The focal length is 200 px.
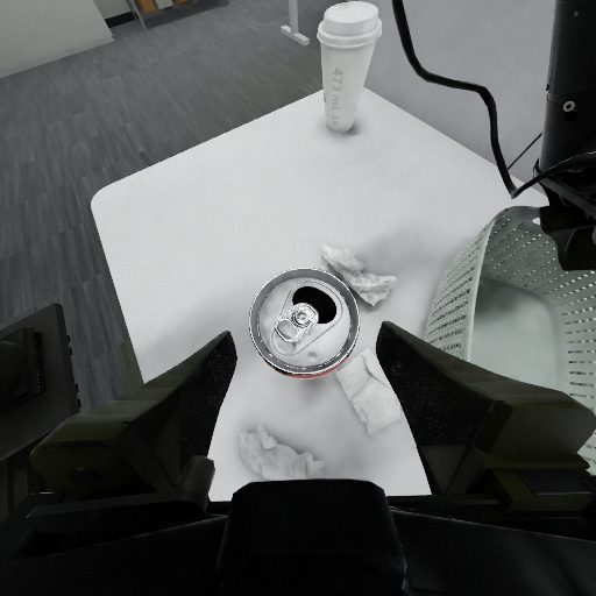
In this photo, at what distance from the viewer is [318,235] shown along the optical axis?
295 mm

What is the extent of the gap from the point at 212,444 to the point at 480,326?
12.57 inches

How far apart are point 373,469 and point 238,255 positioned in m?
0.293

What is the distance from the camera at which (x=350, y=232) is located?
0.964 feet

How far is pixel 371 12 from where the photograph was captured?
270mm

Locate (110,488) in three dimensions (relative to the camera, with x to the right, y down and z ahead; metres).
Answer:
(-0.049, 0.049, 0.052)

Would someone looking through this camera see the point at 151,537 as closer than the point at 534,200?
Yes

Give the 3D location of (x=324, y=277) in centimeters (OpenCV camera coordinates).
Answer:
(1.4, -1.1, 10.7)

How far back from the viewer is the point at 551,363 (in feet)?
0.694

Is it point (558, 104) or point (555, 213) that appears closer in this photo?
point (558, 104)

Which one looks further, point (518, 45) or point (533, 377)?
point (518, 45)

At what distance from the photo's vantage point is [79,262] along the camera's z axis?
1246 mm

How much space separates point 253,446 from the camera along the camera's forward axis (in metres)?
0.186

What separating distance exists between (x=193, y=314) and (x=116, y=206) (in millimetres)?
265

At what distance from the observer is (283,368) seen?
0.290ft

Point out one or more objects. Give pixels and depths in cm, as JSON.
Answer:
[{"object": "large crumpled white tissue", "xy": [253, 445], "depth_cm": 18.6}, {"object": "red cola can", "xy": [321, 313], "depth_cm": 11.4}, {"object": "white paper cup", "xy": [342, 101], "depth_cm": 33.5}]

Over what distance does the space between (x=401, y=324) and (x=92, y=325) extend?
1496 mm

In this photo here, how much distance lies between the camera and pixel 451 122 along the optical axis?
0.345 m
